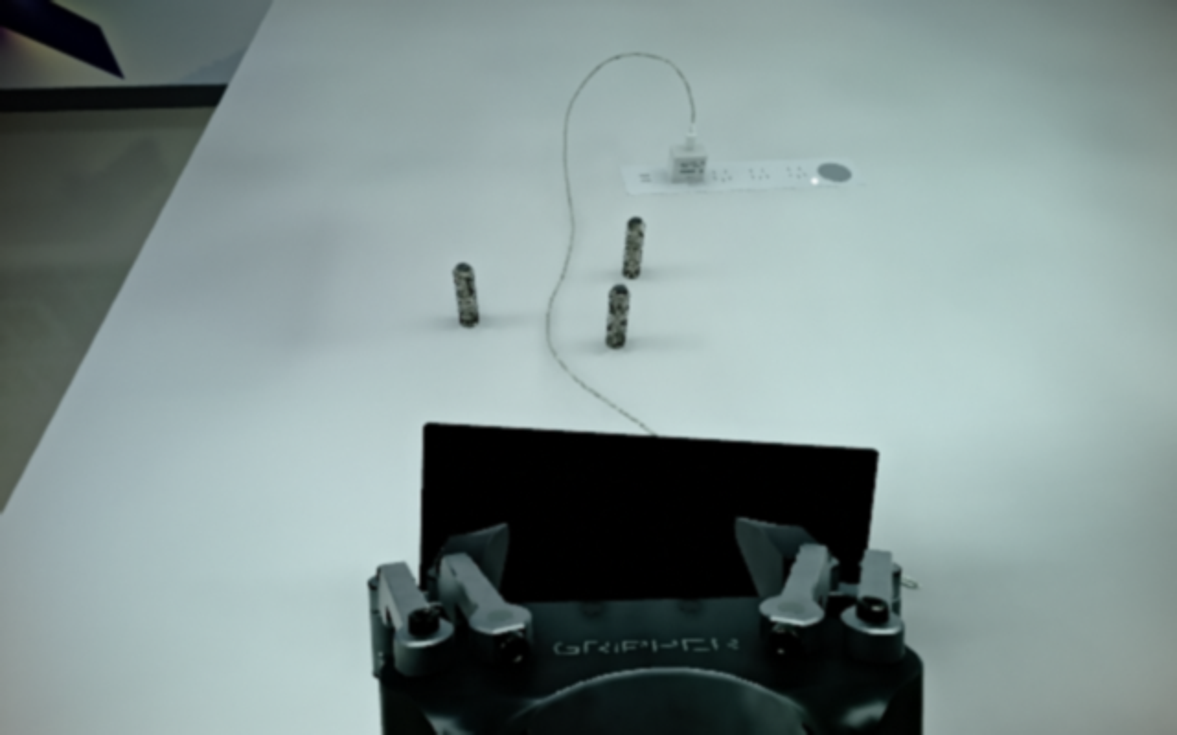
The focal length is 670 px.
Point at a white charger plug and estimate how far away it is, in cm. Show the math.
Position in the image: (681, 164)
Endpoints: (687, 132), (687, 181)
Span in pixels = 181 − 132 = 49 px
Real span ≈ 5.0 cm
Depth = focal length × real span / span in pixels = 670 × 5.0 / 49 = 68.4 cm
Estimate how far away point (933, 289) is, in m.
0.61
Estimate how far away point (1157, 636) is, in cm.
39.7
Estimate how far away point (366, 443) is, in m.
0.47
